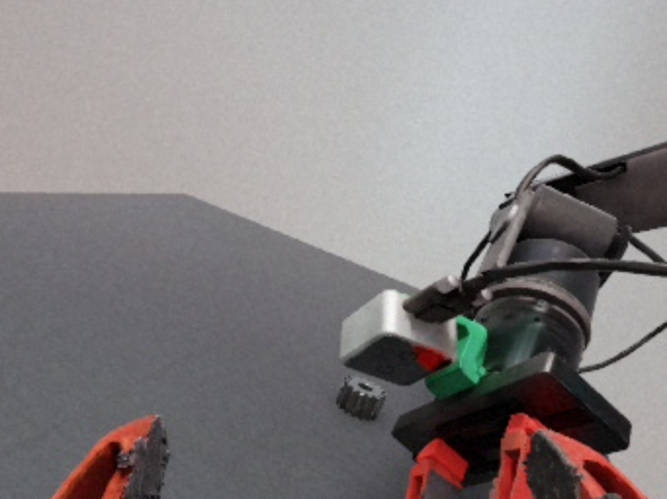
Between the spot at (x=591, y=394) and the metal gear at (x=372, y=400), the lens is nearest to the spot at (x=591, y=394).
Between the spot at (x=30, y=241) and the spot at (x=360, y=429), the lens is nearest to the spot at (x=360, y=429).
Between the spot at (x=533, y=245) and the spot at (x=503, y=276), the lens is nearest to the spot at (x=503, y=276).
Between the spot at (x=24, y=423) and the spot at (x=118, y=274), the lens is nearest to the spot at (x=24, y=423).
